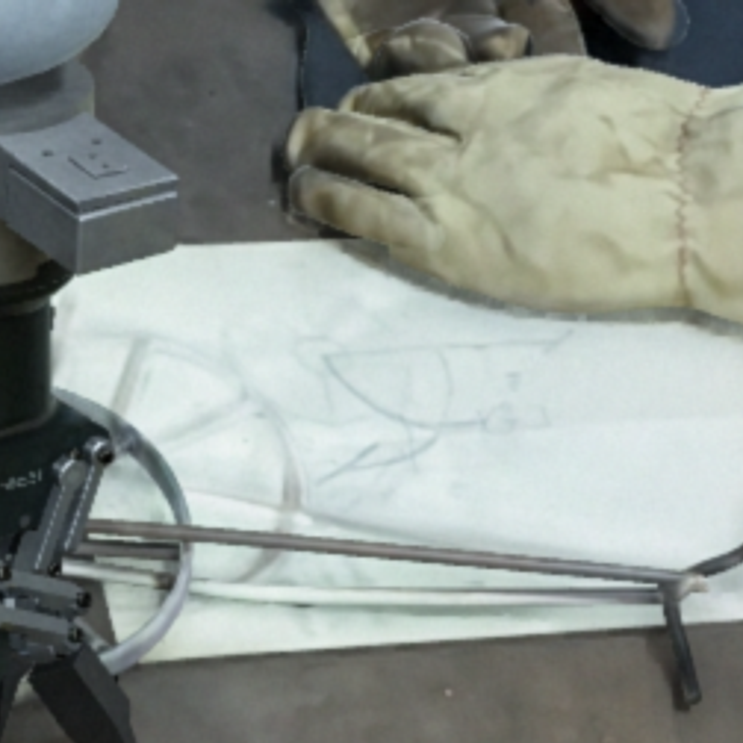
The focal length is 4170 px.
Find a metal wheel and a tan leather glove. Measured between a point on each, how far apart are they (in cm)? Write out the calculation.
Metal wheel: at (163, 617), depth ~ 153.5 cm
Tan leather glove: at (517, 222), depth ~ 167.2 cm
Difference in the image plane ~ 21.4 cm
Depth difference = 167.2 - 153.5 = 13.7 cm
Straight-line distance = sqrt(difference in the image plane**2 + depth difference**2) = sqrt(21.4**2 + 13.7**2) = 25.4 cm
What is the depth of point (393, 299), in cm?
169.8
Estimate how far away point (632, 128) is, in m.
1.672
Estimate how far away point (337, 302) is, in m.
1.694
